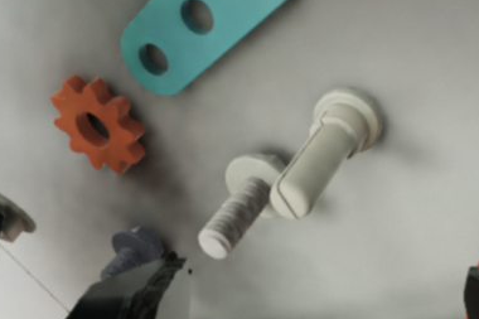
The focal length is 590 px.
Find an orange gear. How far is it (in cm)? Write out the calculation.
Position in the image: (81, 140)
Endpoints: (61, 87), (137, 162)
Apparent size = sqrt((137 - 61)^2 + (162 - 87)^2) = 107 px
Physical size: about 5.2 cm
Depth = focal length * physical size / apparent size = 590 * 5.2 / 107 = 28.7 cm
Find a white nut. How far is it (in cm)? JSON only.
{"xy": [14, 222], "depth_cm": 27.7}
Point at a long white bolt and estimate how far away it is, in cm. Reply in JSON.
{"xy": [230, 226], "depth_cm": 24.2}
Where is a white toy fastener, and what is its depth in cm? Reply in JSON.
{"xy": [359, 126], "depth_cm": 22.4}
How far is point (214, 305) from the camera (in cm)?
37.3
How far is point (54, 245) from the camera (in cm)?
42.2
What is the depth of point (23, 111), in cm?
34.0
